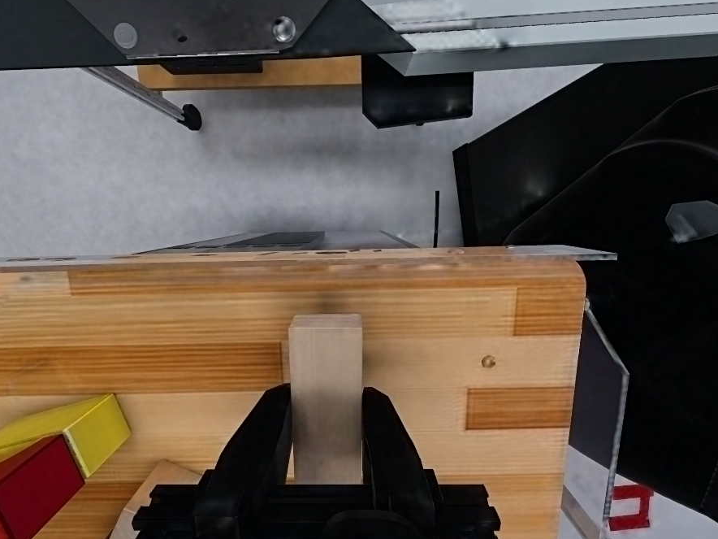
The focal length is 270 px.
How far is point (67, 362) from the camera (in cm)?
15.9
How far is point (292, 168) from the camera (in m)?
0.663
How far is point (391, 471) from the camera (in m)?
0.079
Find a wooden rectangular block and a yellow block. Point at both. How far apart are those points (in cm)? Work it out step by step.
Wooden rectangular block: at (329, 436), depth ~ 11.3 cm
Yellow block: at (98, 421), depth ~ 14.9 cm
Difference across the image ~ 13.0 cm
Depth difference = 14.9 - 11.3 = 3.6 cm
Straight-line distance = sqrt(difference across the image**2 + depth difference**2) = sqrt(13.0**2 + 3.6**2) = 13.5 cm
